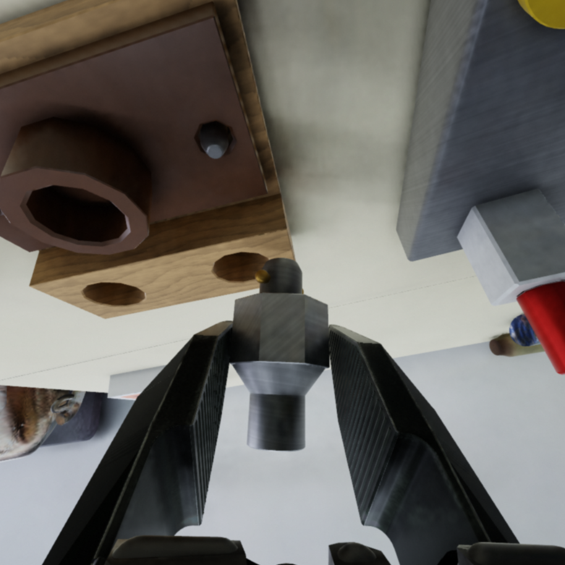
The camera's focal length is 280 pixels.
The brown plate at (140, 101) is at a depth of 6.9 centimeters.
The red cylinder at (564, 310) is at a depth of 9.9 centimeters.
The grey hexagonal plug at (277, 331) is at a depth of 7.8 centimeters.
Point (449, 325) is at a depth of 40.3 centimeters.
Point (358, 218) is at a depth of 15.4 centimeters.
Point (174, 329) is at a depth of 26.6 centimeters.
